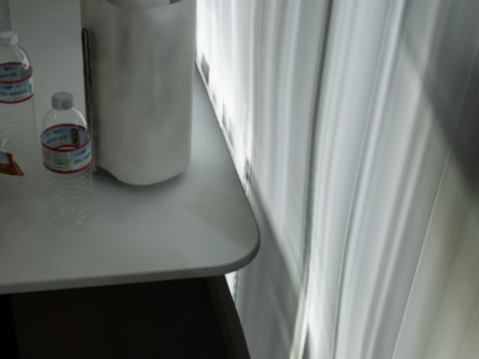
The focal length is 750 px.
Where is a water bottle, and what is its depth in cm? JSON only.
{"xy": [13, 69], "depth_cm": 109.8}
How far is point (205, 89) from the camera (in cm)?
138.3
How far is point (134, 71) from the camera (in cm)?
99.5
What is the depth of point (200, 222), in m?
1.05
